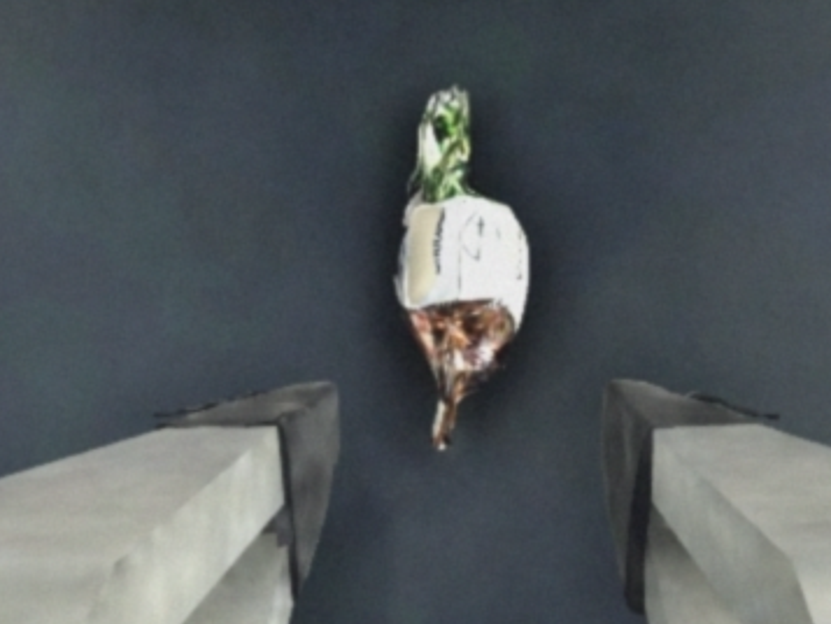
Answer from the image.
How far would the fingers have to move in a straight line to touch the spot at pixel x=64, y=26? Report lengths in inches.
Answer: 5.6 in
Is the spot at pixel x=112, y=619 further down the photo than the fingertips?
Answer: yes
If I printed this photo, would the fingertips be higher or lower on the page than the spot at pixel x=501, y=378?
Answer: lower
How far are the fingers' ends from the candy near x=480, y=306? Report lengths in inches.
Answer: 2.0 in
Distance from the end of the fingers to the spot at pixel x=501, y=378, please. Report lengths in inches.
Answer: 2.2 in
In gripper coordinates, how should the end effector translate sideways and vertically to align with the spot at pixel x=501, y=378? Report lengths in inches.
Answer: right 0.2 in, down 0.6 in
